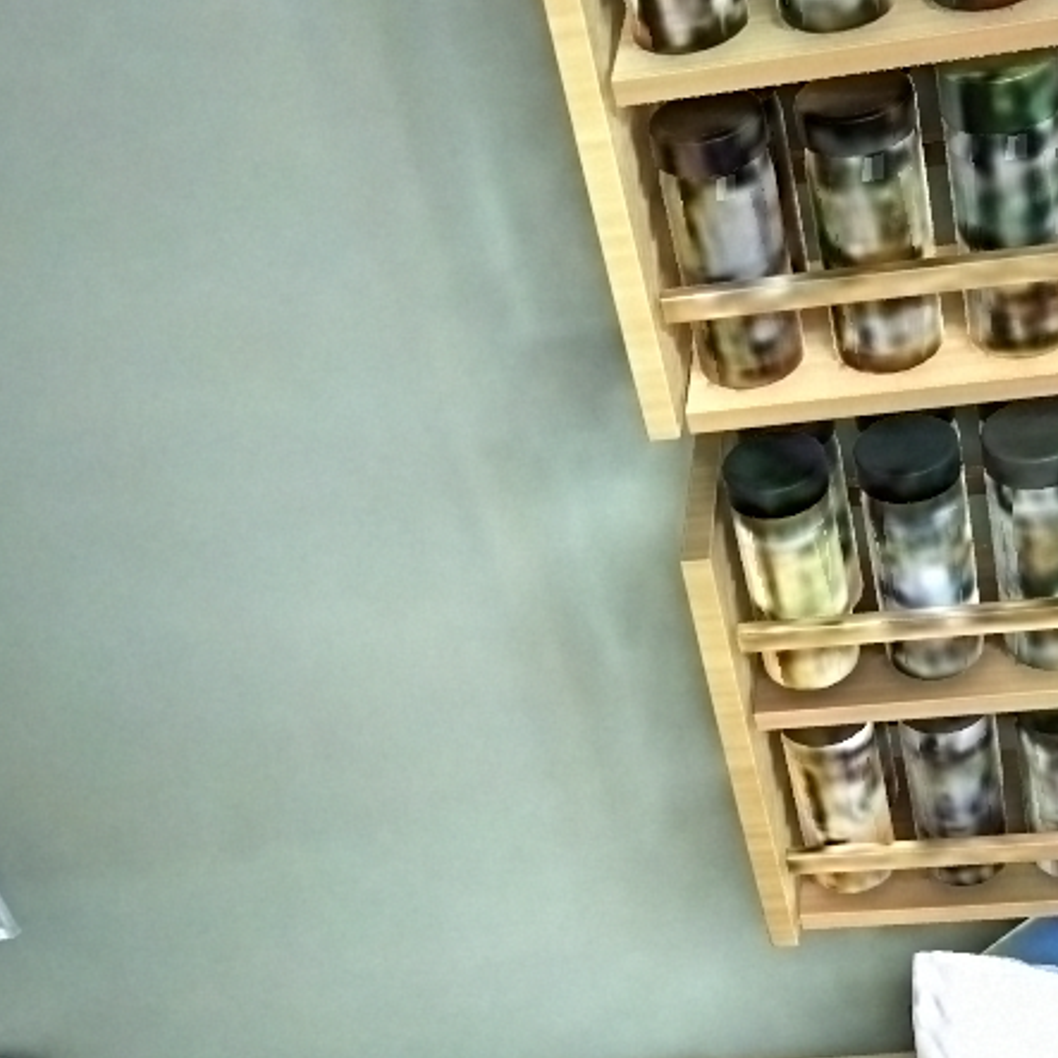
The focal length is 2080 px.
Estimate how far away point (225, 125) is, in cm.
80.8
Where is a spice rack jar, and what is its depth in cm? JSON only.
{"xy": [927, 569], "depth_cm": 80.6}
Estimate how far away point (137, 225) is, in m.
0.839
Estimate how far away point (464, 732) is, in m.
1.006
